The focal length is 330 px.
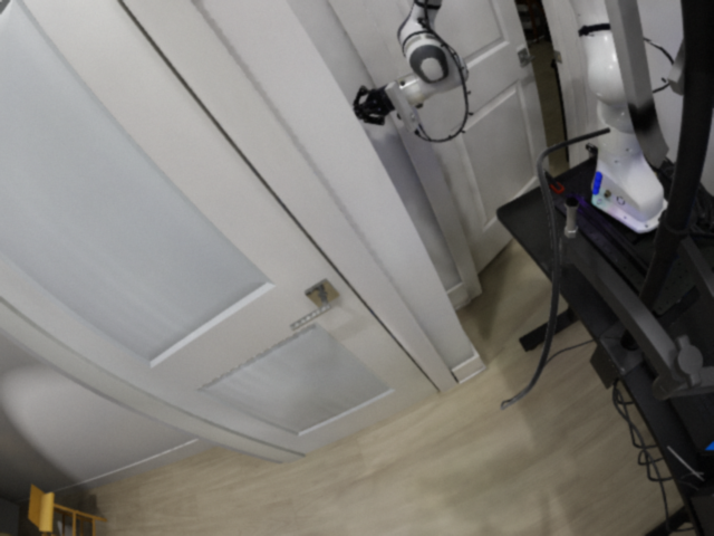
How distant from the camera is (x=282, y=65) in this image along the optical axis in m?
0.47

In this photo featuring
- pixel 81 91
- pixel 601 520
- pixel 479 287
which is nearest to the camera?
pixel 81 91

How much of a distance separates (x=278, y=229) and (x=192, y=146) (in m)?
0.25

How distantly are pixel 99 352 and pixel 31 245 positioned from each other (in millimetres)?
380

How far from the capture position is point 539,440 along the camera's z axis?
1.07 meters

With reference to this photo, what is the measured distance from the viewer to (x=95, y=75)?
1.186ft

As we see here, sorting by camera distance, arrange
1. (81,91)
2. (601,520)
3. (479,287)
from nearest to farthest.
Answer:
(81,91), (601,520), (479,287)

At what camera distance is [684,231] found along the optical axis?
242mm

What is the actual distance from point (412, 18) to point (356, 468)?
171.3 centimetres

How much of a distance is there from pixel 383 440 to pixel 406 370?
0.47 meters

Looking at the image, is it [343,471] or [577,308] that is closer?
[577,308]

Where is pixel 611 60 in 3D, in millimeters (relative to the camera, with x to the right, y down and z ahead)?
(417, -338, 348)

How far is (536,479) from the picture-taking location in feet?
3.20

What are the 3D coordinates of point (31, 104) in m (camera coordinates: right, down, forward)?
(-0.587, -0.295, 0.332)

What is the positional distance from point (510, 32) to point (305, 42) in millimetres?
1141

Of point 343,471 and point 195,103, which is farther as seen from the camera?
point 343,471

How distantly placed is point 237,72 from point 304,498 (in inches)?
67.79

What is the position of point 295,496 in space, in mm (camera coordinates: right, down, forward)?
(-314, 1156, 1376)

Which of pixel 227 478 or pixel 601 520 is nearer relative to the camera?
pixel 601 520

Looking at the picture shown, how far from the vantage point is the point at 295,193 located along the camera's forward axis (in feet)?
2.01

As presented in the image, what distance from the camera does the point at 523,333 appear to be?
138.9cm

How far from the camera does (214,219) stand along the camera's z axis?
61.0 centimetres

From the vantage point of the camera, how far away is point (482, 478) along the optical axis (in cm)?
108.5
